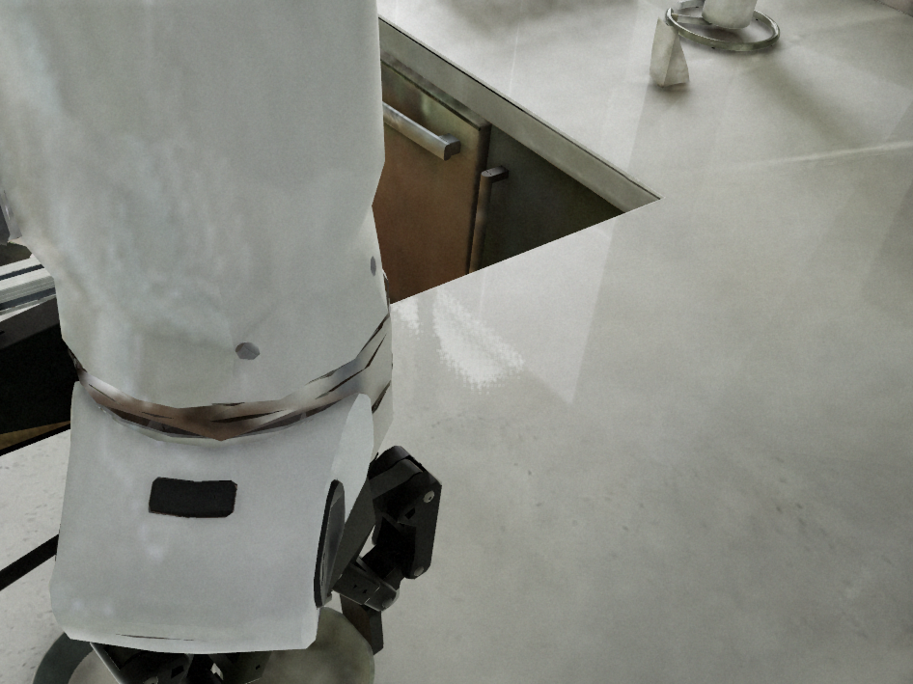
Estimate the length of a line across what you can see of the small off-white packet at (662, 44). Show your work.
Real span: about 6.6 cm
Endpoints: (657, 22), (671, 84)
Span in pixels = sqrt((671 - 657)^2 + (84 - 22)^2) = 64 px
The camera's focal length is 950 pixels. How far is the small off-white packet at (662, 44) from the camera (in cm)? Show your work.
Distance = focal length * real span / span in pixels = 950 * 6.6 / 64 = 98.0 cm
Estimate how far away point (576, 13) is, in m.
1.17
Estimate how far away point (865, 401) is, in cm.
69.9
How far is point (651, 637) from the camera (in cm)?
54.0
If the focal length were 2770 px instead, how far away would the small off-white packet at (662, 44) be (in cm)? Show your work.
Distance = focal length * real span / span in pixels = 2770 * 6.6 / 64 = 285.7 cm
